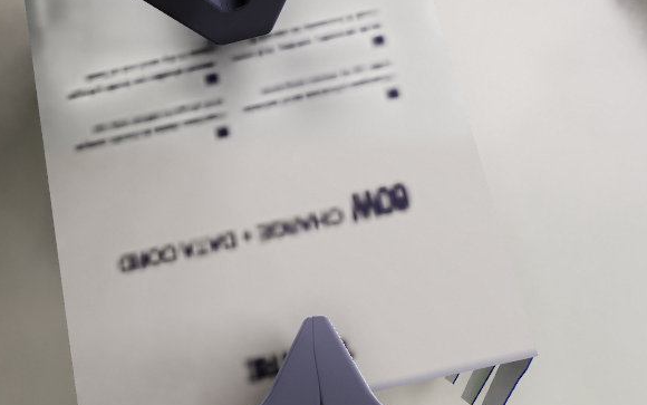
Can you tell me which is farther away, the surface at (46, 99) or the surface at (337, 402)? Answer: the surface at (46, 99)
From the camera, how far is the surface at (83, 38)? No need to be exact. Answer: 5 inches
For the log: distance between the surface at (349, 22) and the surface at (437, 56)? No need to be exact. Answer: 1 inch
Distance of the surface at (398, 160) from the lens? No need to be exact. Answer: 5 inches
